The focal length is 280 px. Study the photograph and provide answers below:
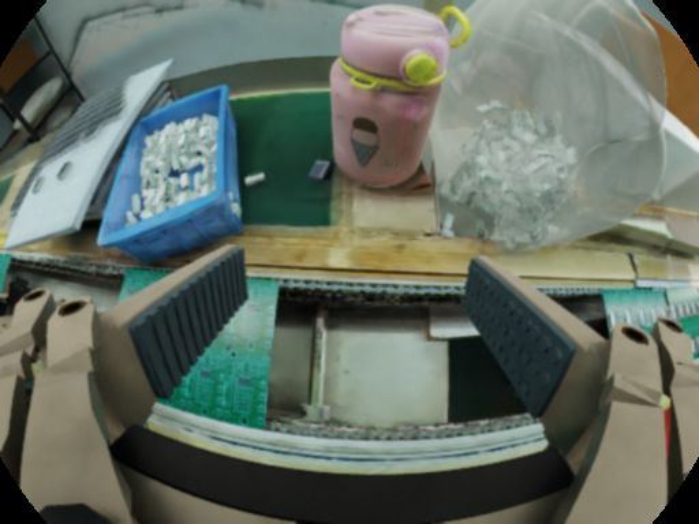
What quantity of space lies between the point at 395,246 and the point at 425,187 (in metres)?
0.075

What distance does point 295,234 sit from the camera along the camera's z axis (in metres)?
0.238

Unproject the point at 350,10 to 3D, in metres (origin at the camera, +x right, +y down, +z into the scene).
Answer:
(0.004, -1.441, 1.112)

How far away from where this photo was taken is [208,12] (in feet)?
3.383

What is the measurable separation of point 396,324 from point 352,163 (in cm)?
19.2

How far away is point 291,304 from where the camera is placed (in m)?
0.332

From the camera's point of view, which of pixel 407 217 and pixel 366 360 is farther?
pixel 366 360

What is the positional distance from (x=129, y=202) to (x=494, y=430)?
404mm

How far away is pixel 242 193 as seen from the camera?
0.853 ft

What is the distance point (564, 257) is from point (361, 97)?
0.824 ft

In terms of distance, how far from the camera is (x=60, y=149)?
21.0 cm

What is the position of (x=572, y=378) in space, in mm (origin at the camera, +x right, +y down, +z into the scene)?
(41, 21, 36)

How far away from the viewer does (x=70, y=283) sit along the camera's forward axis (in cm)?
34.1

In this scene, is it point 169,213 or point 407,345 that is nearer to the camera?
point 169,213

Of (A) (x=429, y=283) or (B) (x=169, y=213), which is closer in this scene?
(B) (x=169, y=213)

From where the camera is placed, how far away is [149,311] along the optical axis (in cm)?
4.4

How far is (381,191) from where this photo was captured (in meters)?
0.258
